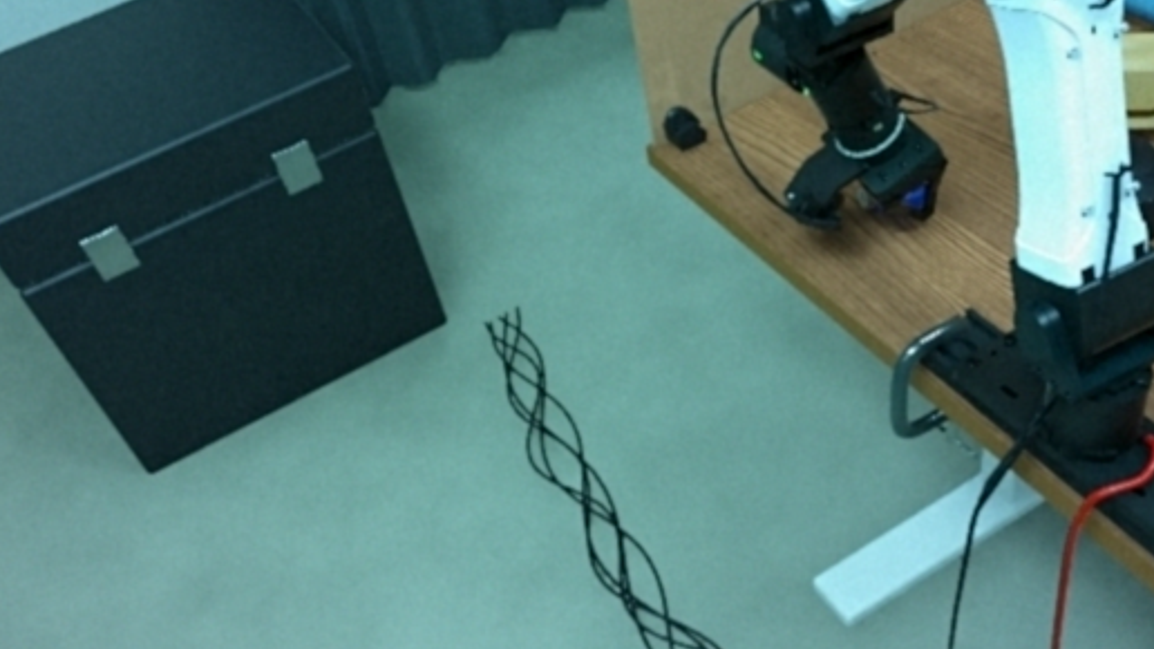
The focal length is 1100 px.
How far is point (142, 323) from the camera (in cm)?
181.6
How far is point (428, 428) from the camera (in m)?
1.952
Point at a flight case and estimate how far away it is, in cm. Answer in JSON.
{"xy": [133, 207], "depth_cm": 169.9}
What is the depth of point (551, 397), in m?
1.939
